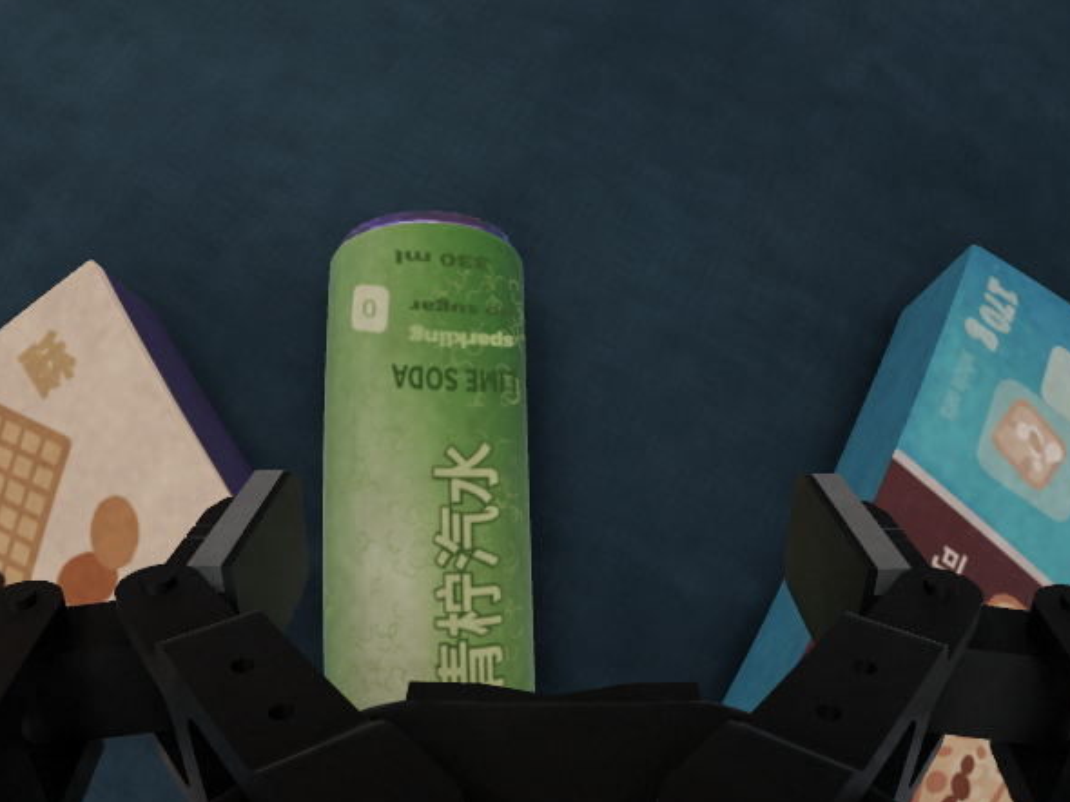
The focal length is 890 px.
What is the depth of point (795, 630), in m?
0.22
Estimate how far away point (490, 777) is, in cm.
7.7
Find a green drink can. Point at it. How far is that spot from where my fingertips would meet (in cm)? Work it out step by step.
Where the fingertips would meet: pixel (547, 509), depth: about 15.6 cm
Green drink can: pixel (398, 581), depth: about 20.8 cm
Ahead = object depth - fingertip depth = 20.8 - 15.6 = 5.2 cm
Right of the fingertips: about -3.6 cm
Down from the fingertips: about 2.2 cm
Total distance = sqrt(ahead^2 + right^2 + down^2) = sqrt(5.2^2 + (-3.6)^2 + 2.2^2) = 6.7 cm
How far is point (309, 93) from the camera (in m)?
0.30
